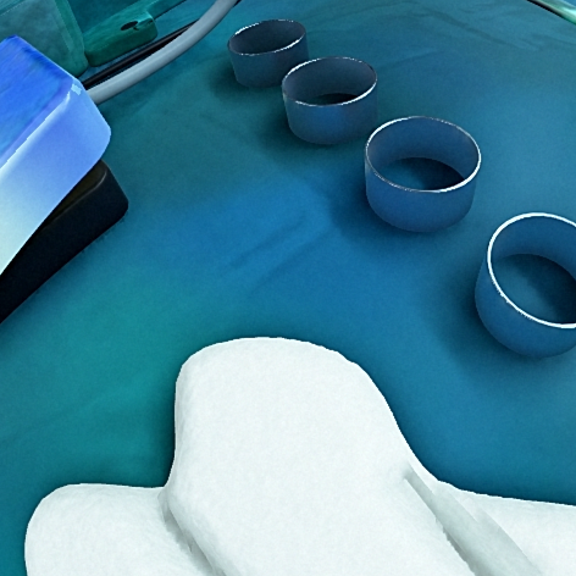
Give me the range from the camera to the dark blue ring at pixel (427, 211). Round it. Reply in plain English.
The camera is 8cm from the dark blue ring at pixel (427, 211).
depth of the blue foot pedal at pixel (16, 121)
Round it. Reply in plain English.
Looks like 7cm.
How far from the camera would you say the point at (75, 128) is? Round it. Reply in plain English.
Estimated at 7cm.
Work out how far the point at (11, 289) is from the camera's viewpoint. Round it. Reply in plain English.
I'd estimate 9cm.
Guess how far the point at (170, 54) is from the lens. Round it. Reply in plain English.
The depth is 12cm.
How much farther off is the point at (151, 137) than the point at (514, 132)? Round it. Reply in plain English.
About 2cm.
